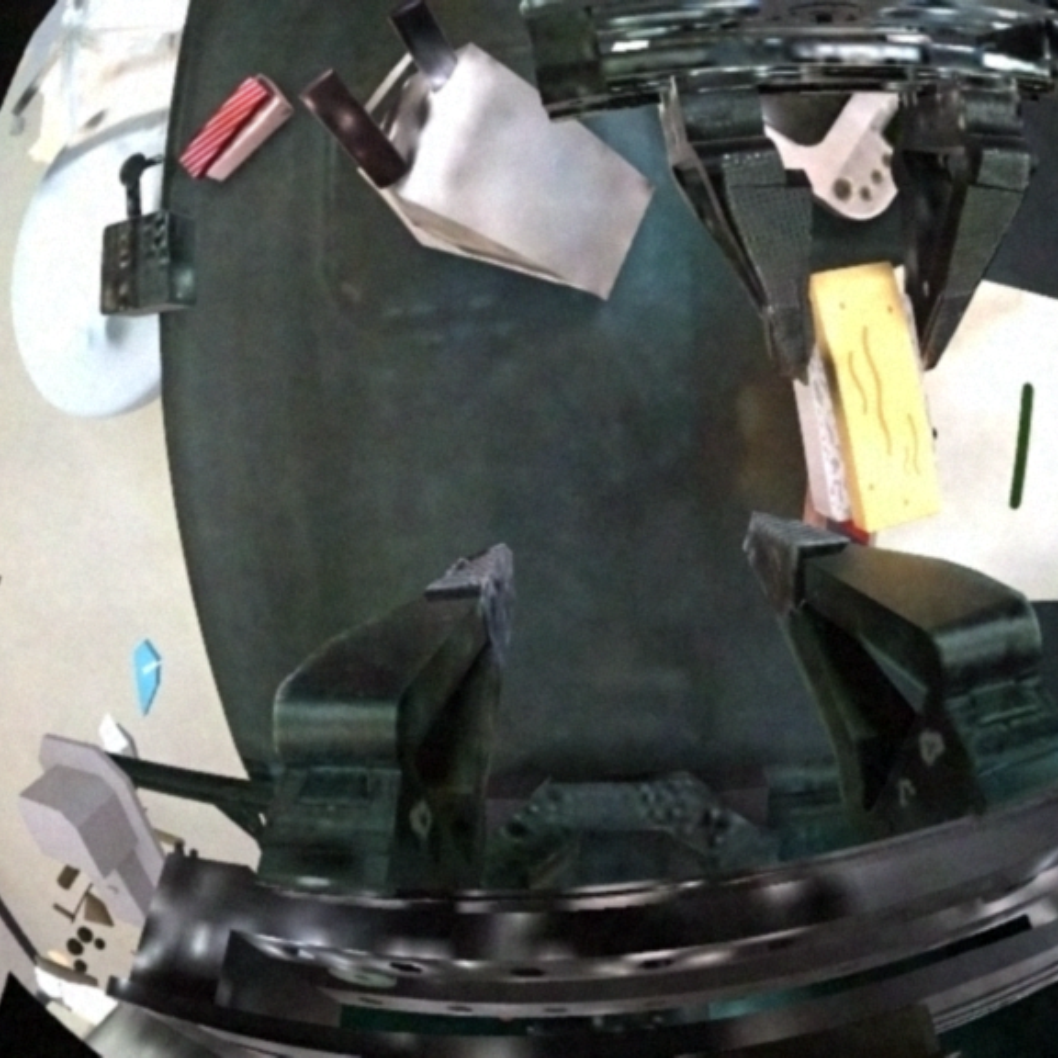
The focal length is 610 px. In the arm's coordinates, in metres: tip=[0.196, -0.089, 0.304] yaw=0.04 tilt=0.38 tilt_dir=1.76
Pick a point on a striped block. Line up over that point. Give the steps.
Striped block: at (267, 112)
Going straight down, the gripper lands at: (624, 459)
Offset right in the image: about -0.206 m
Offset up in the image: about 0.255 m
Image right, in the arm's axes = (cos(yaw), sin(yaw)) = (cos(0.04), sin(0.04)) = (0.999, 0.040)
Image up, in the arm's axes = (-sin(yaw), cos(yaw)) = (-0.040, 0.999)
Move = offset right * image right + offset up * image up = -0.206 * (0.999, 0.040) + 0.255 * (-0.040, 0.999) = (-0.216, 0.247) m
New position = tip + move = (0.196, -0.089) + (-0.216, 0.247) = (-0.020, 0.158) m
Distance to move = sqrt((-0.216)^2 + 0.247^2) = 0.328 m
Already lined up (within 0.02 m)? 0.328 >= 0.02, so no
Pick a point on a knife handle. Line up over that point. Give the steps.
Knife handle: at (337, 118)
Going straight down, the gripper lands at: (624, 459)
Offset right in the image: about -0.092 m
Offset up in the image: about 0.158 m
Image right, in the arm's axes = (cos(yaw), sin(yaw)) = (cos(0.04), sin(0.04)) = (0.999, 0.040)
Image up, in the arm's axes = (-sin(yaw), cos(yaw)) = (-0.040, 0.999)
Move = offset right * image right + offset up * image up = -0.092 * (0.999, 0.040) + 0.158 * (-0.040, 0.999) = (-0.098, 0.154) m
New position = tip + move = (0.196, -0.089) + (-0.098, 0.154) = (0.098, 0.065) m
Distance to move = sqrt((-0.098)^2 + 0.154^2) = 0.183 m
Already lined up (within 0.02 m)? 0.183 >= 0.02, so no
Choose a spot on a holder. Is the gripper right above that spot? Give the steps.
Holder: at (483, 127)
Going straight down, the gripper lands at: (624, 459)
Offset right in the image: about -0.045 m
Offset up in the image: about 0.161 m
Image right, in the arm's axes = (cos(yaw), sin(yaw)) = (cos(0.04), sin(0.04)) = (0.999, 0.040)
Image up, in the arm's axes = (-sin(yaw), cos(yaw)) = (-0.040, 0.999)
Move = offset right * image right + offset up * image up = -0.045 * (0.999, 0.040) + 0.161 * (-0.040, 0.999) = (-0.051, 0.159) m
New position = tip + move = (0.196, -0.089) + (-0.051, 0.159) = (0.145, 0.070) m
Distance to move = sqrt((-0.051)^2 + 0.159^2) = 0.167 m
Lined up (within 0.02 m)? 0.167 >= 0.02, so no
